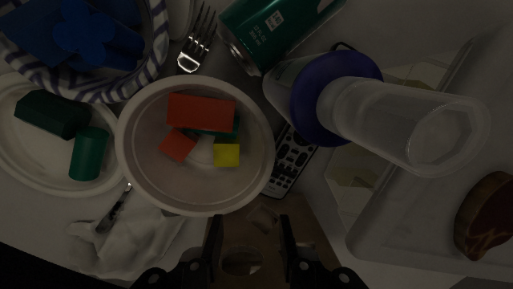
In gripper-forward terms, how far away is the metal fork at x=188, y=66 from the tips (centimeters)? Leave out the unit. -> 10.0
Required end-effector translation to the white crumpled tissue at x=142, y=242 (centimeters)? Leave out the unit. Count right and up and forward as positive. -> (-16.6, -12.1, 9.7)
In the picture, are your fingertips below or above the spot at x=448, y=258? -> above
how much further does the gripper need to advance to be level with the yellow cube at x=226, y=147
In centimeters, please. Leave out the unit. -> 7.9
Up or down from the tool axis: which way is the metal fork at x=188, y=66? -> up
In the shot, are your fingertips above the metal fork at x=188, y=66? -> no
